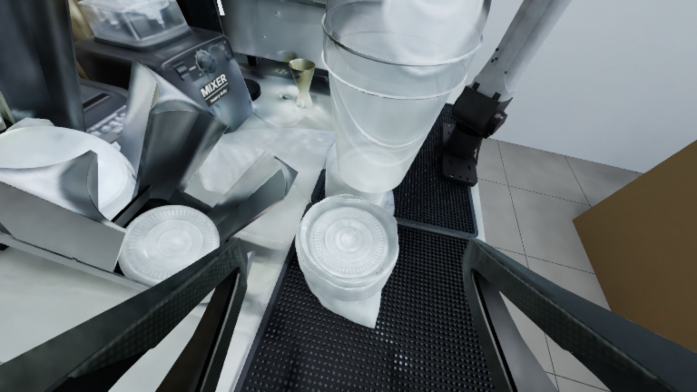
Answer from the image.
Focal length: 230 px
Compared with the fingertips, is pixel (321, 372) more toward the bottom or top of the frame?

Pixel (321, 372) is nearer the bottom of the frame than the fingertips.

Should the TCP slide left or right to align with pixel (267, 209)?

Pretty sure it's left.

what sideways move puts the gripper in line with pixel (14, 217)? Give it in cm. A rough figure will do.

21 cm left to line up with pixel (14, 217).

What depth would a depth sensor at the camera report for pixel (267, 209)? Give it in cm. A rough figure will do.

That's 23 cm.

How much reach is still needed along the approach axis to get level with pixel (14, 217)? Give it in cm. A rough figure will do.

Looks like 4 cm.

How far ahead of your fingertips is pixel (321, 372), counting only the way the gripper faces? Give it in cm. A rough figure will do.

Approximately 4 cm.

